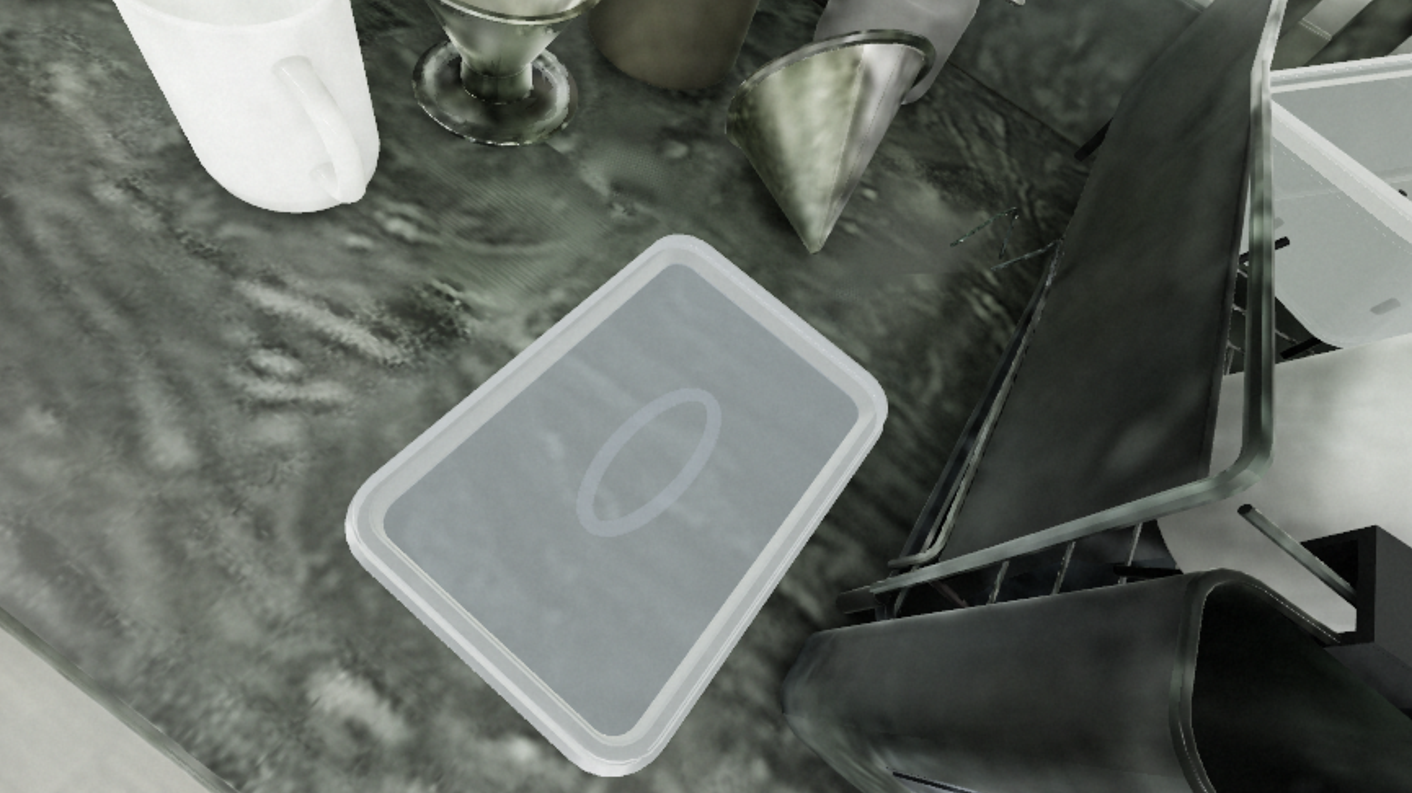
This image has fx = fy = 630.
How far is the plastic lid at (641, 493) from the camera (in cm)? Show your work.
True size ≈ 14.7 cm
Opposite edges: (504, 365), (762, 606)
Size in the image = √((762 − 504)² + (606 − 365)²) = 353 px
Depth = focal length × true size / size in the image = 630 × 14.7 / 353 = 26.2 cm
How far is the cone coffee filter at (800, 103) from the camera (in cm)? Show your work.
True size ≈ 7.1 cm
Opposite edges: (751, 73), (876, 150)
Size in the image = √((876 − 751)² + (150 − 73)²) = 147 px
Depth = focal length × true size / size in the image = 630 × 7.1 / 147 = 30.4 cm
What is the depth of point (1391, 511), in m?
0.136
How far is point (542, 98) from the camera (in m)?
0.353
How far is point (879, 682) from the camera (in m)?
0.189
